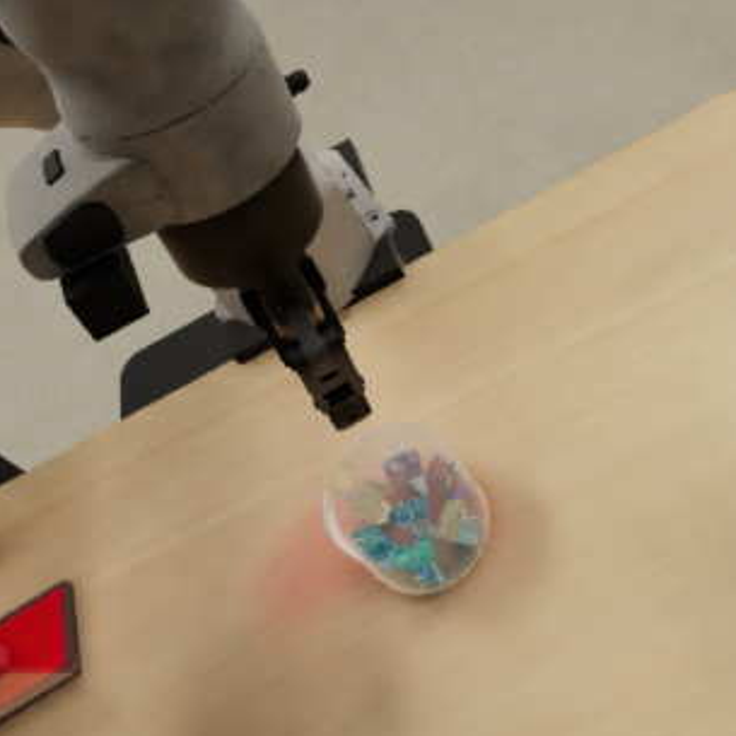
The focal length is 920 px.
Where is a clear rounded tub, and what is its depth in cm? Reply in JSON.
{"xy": [469, 551], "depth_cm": 59.2}
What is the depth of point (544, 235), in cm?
75.3
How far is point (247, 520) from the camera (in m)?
0.714
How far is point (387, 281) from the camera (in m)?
0.796
